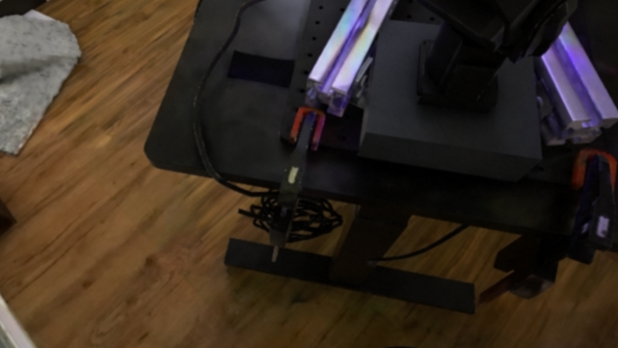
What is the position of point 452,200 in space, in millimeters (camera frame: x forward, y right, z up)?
(401, 129, -25)

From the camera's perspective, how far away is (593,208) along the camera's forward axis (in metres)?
0.36

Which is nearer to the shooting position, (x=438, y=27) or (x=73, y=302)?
(x=438, y=27)

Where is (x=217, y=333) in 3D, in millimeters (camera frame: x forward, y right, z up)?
(1018, -241, -411)

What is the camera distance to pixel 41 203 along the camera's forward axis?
114.7cm

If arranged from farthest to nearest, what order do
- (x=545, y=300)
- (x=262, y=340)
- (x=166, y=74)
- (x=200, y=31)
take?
(x=166, y=74)
(x=545, y=300)
(x=262, y=340)
(x=200, y=31)

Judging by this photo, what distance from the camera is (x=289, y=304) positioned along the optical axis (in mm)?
1066

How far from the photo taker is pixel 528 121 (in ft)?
1.24

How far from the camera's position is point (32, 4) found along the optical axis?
1520 mm

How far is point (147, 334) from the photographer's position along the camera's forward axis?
1001 mm

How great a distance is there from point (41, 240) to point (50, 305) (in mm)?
200

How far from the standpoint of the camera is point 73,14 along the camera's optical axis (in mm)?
1531

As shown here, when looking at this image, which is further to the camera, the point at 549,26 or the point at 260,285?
the point at 260,285

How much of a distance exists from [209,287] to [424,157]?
2.773ft

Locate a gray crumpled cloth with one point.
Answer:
[15,53]

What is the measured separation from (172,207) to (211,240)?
164mm

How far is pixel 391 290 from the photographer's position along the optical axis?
101.9cm

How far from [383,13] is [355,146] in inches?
5.51
